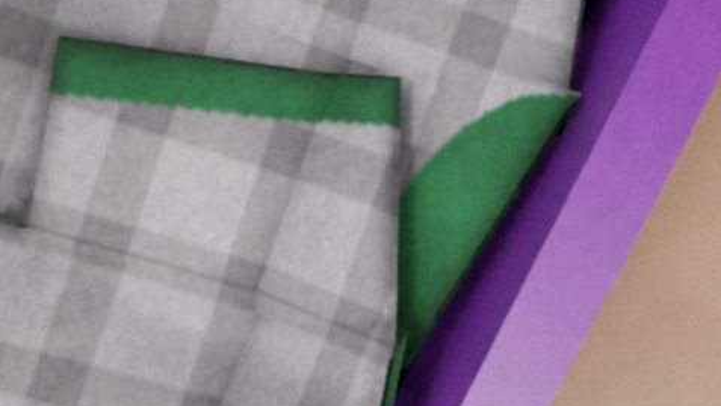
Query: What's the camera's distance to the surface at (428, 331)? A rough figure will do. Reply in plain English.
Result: Close to 31 cm.
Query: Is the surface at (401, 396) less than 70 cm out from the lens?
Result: yes
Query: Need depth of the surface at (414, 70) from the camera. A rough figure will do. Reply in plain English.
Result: Depth: 31 cm.
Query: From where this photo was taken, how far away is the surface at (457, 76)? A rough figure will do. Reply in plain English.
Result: 31 cm from the camera.
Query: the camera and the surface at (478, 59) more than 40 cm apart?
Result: no
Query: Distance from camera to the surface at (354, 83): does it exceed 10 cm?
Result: yes
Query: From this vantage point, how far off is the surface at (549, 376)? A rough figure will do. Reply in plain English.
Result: That's 28 cm.
